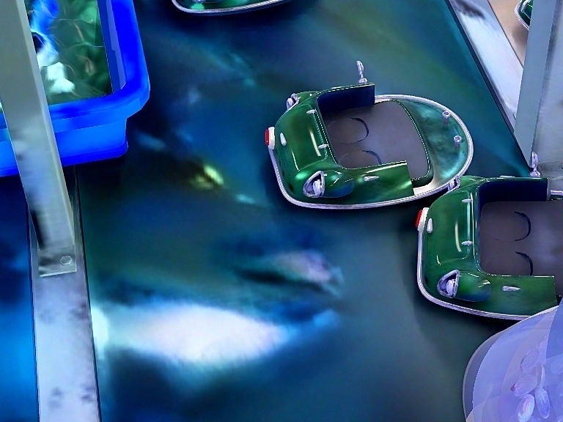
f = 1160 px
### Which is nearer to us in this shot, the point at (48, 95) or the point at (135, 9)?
the point at (48, 95)

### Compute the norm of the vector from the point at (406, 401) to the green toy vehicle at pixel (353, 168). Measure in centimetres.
21.1 centimetres

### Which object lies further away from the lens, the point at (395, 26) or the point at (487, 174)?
the point at (395, 26)

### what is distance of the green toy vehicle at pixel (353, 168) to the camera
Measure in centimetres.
99.0 centimetres

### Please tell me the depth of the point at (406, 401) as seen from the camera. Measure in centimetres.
88.9 centimetres

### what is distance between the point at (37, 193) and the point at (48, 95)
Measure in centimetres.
14.3 centimetres

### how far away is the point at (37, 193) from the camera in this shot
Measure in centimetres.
95.0 centimetres

